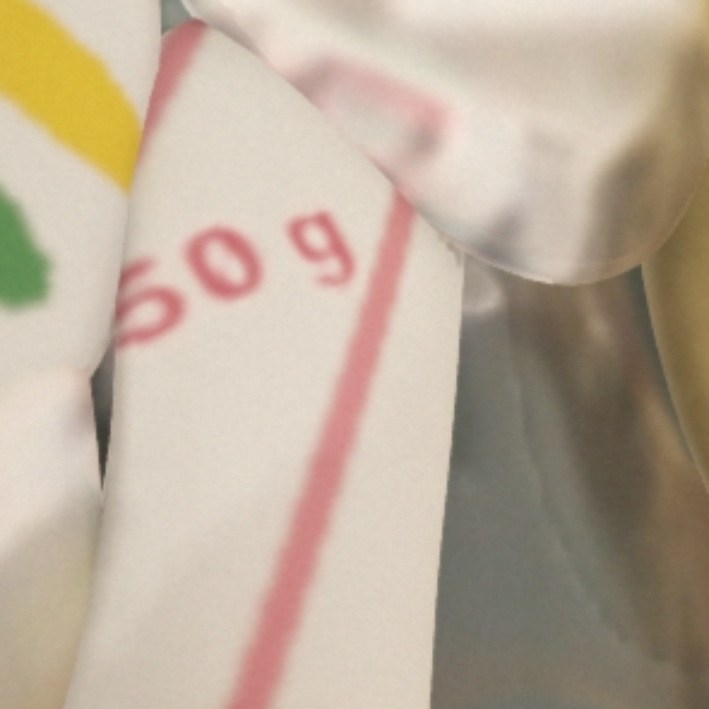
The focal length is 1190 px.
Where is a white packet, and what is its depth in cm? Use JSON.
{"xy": [294, 289], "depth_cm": 22.7}
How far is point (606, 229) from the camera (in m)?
0.270
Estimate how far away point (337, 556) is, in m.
0.207
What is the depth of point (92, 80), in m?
0.229
